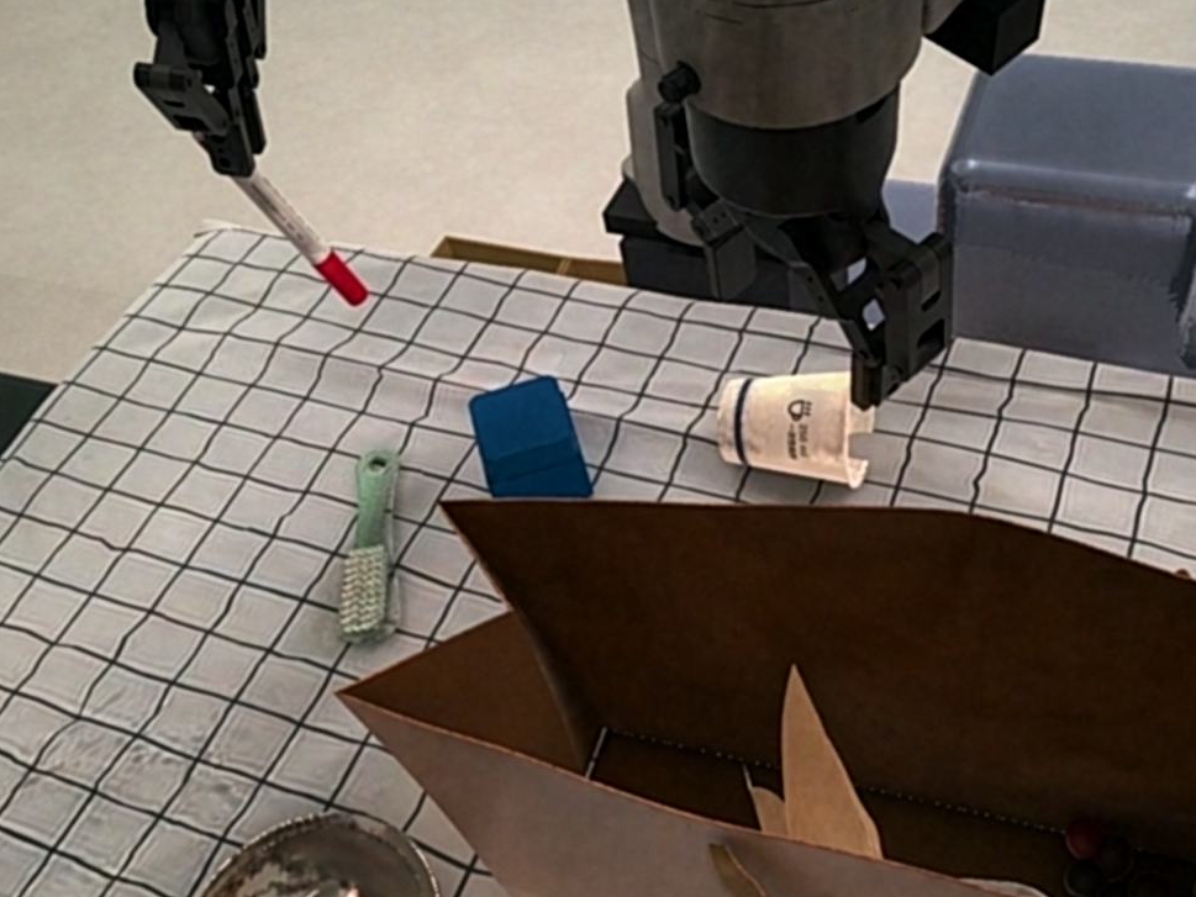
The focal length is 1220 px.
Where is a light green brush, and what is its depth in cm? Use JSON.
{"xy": [368, 573], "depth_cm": 76.9}
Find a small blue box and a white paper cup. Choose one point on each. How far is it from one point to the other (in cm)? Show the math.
Small blue box: pixel (539, 467), depth ~ 76.9 cm
White paper cup: pixel (751, 409), depth ~ 75.5 cm
Difference across the image ~ 13.7 cm
Depth difference = 76.9 - 75.5 = 1.4 cm
Straight-line distance = sqrt(difference across the image**2 + depth difference**2) = sqrt(13.7**2 + 1.4**2) = 13.8 cm
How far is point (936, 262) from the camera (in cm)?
43.1
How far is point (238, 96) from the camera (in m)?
0.64
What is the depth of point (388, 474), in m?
0.83
